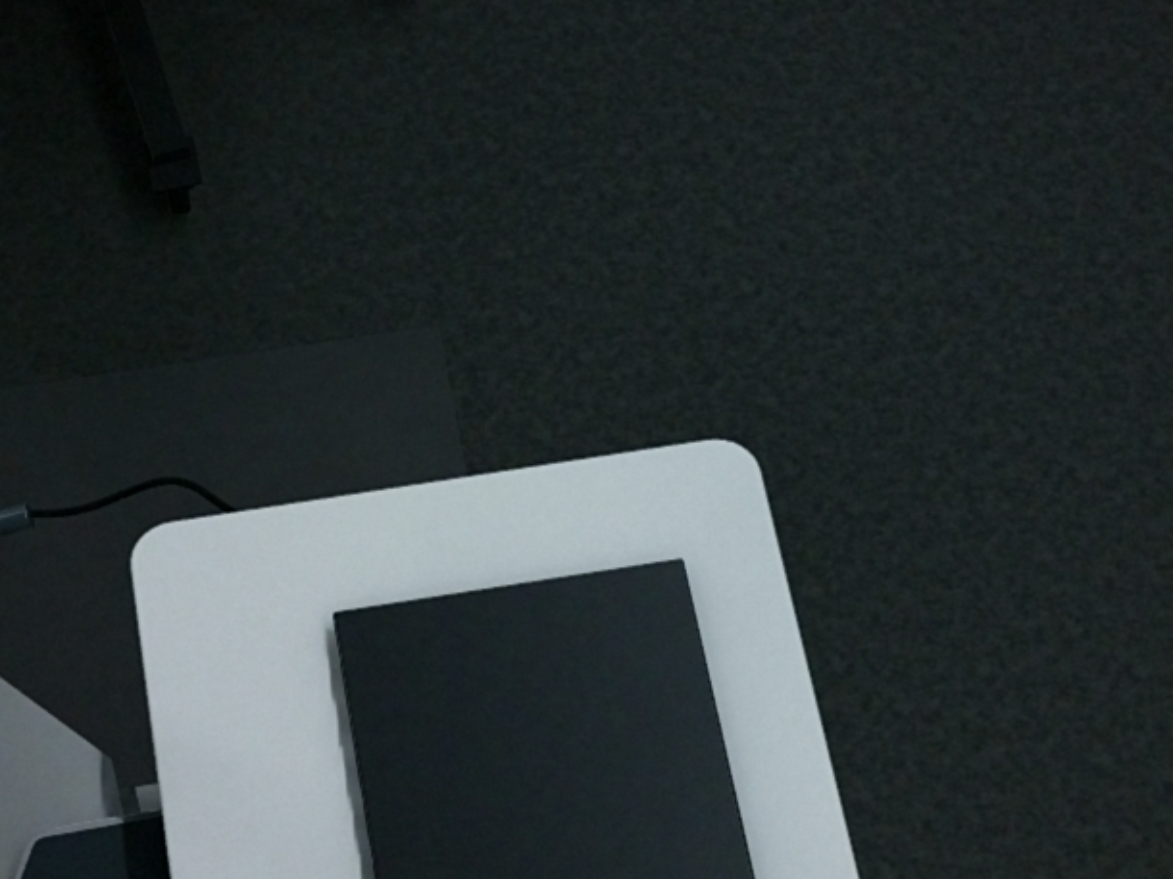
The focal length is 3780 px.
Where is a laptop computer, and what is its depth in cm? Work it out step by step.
Location: (552, 853)
Edges: (369, 842), (734, 783)
Span in pixels = √((734 - 369)² + (842 - 783)²) = 370 px
Actual span ≈ 22.9 cm
Depth = focal length · actual span / span in pixels = 3780 · 22.9 / 370 = 234.0 cm
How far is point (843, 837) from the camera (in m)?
2.345
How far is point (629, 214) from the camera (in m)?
3.647
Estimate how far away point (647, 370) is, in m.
3.544
